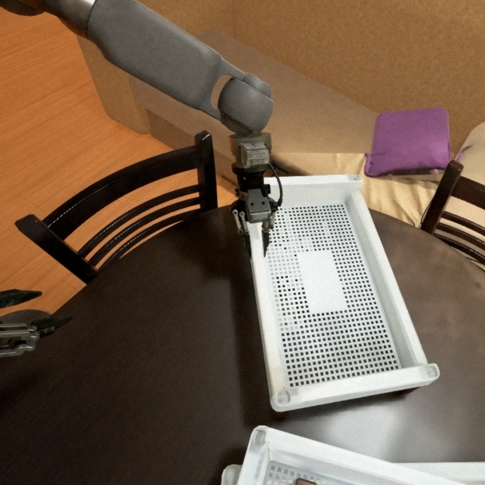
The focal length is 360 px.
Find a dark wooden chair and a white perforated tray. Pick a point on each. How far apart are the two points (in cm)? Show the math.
Dark wooden chair: at (58, 220), depth ≈ 71.6 cm
White perforated tray: at (336, 192), depth ≈ 90.9 cm
Difference in the image plane ≈ 58.6 cm
Depth difference = 90.9 - 71.6 = 19.3 cm
Distance = √(difference in the image plane² + depth difference²) = √(58.6² + 19.3²) = 61.7 cm
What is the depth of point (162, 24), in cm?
52.2
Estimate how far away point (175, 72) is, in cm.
54.8
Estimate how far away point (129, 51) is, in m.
0.525
